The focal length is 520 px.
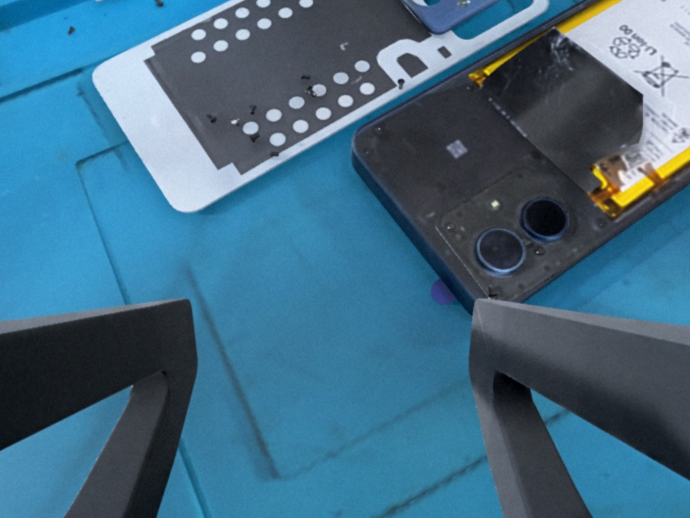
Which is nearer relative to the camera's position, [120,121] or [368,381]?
[368,381]

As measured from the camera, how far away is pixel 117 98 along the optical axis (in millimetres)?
179

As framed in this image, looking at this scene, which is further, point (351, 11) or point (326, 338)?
point (351, 11)

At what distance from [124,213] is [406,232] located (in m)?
0.091

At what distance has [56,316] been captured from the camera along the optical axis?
0.190 feet

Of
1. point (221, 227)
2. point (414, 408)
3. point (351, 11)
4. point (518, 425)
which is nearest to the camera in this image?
point (518, 425)

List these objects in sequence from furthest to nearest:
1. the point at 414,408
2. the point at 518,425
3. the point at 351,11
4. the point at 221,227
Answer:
the point at 351,11
the point at 221,227
the point at 414,408
the point at 518,425

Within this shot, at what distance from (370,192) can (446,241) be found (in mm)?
33

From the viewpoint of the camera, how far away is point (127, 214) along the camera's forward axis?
0.167 meters

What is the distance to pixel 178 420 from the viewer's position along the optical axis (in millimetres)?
84

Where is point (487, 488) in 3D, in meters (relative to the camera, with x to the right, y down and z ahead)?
(0.037, 0.059, 0.134)

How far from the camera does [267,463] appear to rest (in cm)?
13.8

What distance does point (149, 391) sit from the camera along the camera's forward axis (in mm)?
79

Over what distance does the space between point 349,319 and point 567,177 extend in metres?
0.080

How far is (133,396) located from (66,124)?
137mm

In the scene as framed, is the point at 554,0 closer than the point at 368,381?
No

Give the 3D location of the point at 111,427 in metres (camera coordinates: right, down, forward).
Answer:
(-0.063, 0.046, 0.141)

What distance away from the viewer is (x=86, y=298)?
15.5 centimetres

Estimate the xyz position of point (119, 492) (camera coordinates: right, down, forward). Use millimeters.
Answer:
(-30, 31, 68)

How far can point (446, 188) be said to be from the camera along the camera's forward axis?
0.517 ft

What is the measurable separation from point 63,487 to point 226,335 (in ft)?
0.183

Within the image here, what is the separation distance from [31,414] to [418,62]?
17.0cm

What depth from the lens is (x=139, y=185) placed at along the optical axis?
17.1cm
